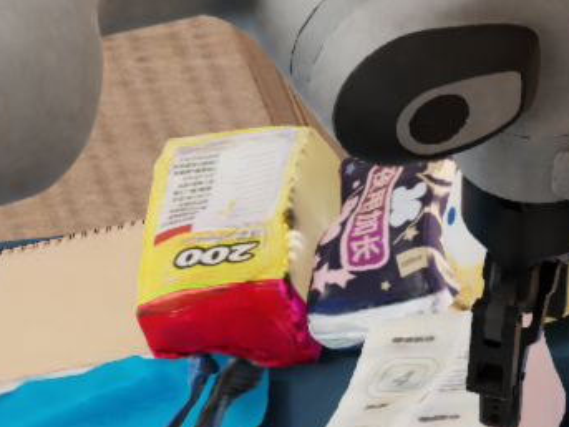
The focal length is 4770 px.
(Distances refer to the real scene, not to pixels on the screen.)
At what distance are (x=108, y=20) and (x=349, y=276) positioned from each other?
543 mm

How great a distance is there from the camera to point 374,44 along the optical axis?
92.69 inches

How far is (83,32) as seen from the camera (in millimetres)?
2272

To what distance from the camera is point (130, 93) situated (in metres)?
4.00

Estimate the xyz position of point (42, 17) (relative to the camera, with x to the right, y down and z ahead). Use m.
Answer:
(-0.115, -0.093, 2.260)

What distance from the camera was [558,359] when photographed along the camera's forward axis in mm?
2851

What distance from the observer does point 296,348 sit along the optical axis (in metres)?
2.91

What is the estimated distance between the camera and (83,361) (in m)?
2.98

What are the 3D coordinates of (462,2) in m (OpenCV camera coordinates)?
(0.088, -0.104, 2.363)

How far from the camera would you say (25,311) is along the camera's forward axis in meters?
3.05

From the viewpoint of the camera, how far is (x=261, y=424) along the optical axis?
2.87 m

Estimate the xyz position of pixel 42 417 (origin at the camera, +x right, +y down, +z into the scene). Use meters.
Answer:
(-0.150, 0.126, 2.946)

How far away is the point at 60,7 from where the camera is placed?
2.27 m

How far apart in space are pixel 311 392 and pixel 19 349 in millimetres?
215

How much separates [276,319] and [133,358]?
101mm
